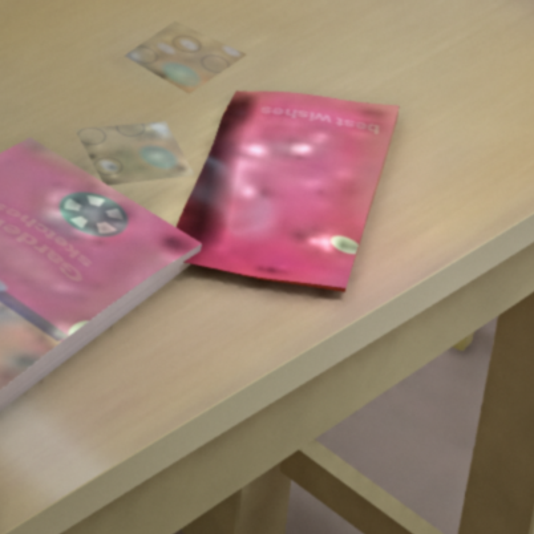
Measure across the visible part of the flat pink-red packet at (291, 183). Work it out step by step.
Actual size ≈ 11.7 cm
Endpoints: (204, 164), (372, 202)
Size in pixels = √((372 - 204)² + (202 - 164)²) = 172 px
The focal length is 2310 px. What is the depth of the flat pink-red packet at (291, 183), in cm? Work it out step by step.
Depth = focal length × actual size / size in pixels = 2310 × 11.7 / 172 = 157.1 cm
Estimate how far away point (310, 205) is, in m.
1.551
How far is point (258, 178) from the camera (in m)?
1.566
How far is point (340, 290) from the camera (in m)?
1.492
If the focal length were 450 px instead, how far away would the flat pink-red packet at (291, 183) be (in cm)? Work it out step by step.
Depth = focal length × actual size / size in pixels = 450 × 11.7 / 172 = 30.6 cm
